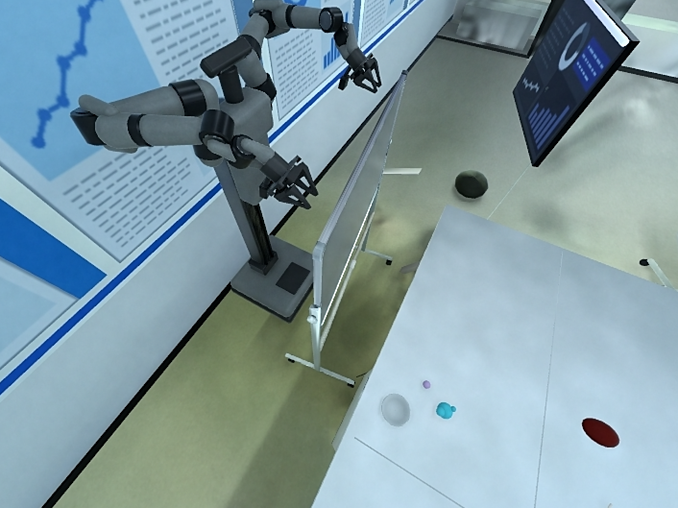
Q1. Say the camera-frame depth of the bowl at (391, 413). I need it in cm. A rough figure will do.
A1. 97 cm

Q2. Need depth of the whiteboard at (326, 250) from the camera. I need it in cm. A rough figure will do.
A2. 67 cm

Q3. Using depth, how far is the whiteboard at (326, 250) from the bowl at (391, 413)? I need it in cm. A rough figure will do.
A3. 67 cm

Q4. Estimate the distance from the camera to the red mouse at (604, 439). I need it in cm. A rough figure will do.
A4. 94 cm

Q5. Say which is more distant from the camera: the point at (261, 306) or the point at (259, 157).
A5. The point at (261, 306)

